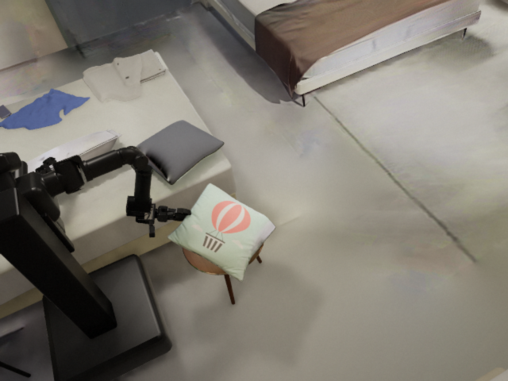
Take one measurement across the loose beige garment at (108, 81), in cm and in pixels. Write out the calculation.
True span ≈ 41.6 cm
Edges: (87, 85), (141, 76)
Apparent span = sqrt((141 - 87)^2 + (85 - 76)^2) = 55 px
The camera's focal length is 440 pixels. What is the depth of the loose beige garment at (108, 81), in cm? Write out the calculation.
Depth = focal length * true span / apparent span = 440 * 41.6 / 55 = 332.8 cm
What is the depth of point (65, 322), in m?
2.313
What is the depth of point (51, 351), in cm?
222.5
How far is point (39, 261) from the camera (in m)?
1.715
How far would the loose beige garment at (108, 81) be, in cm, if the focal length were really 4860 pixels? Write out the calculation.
Depth = focal length * true span / apparent span = 4860 * 41.6 / 55 = 3675.9 cm
